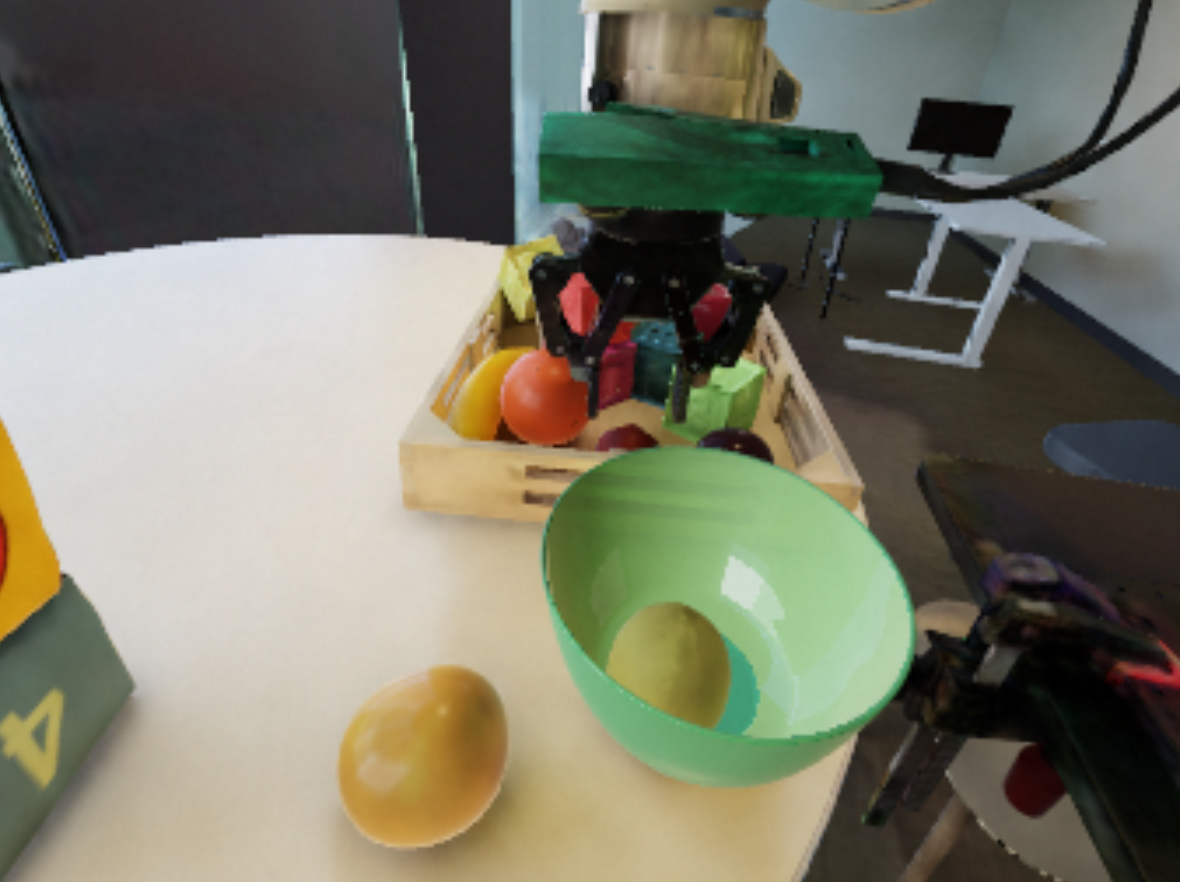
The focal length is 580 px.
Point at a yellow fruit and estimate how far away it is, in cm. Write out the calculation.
Pixel: (446, 722)
Endpoints: (339, 756), (506, 756)
Size in the image = 506 - 339 = 167 px
Real size ≈ 5.9 cm
Distance from the camera = focal length * real size / size in the image = 580 * 5.9 / 167 = 20.5 cm
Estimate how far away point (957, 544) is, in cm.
44.7
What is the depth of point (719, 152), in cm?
22.4
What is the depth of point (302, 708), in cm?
26.1
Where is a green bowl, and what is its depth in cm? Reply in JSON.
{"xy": [681, 516], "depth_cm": 32.1}
